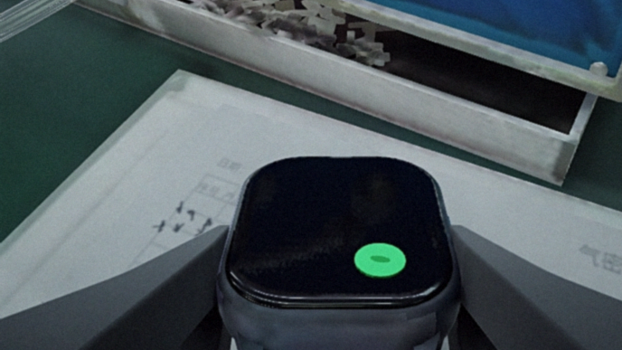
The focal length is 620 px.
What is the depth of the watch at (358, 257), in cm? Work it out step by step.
Real size ≈ 3.7 cm
Opposite edges: (221, 257), (456, 257)
Size in the image = 456 − 221 = 235 px
Distance = focal length × real size / size in the image = 620 × 3.7 / 235 = 9.8 cm
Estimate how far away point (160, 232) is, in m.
0.171
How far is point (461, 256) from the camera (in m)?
0.094
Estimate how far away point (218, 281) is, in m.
0.093
